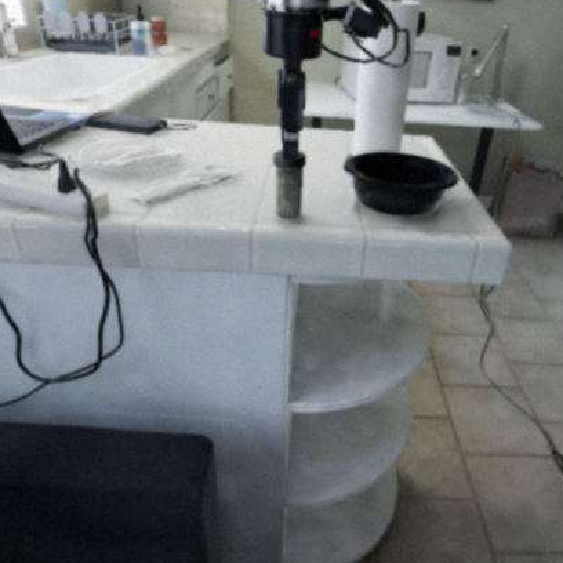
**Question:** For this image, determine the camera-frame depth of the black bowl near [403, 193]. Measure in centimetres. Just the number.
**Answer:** 69.9

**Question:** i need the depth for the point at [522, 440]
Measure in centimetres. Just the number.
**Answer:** 152.6

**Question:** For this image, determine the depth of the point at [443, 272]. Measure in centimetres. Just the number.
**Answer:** 67.2

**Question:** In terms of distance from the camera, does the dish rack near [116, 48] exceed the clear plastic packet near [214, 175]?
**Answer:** yes

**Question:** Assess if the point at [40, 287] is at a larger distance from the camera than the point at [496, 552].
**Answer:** no

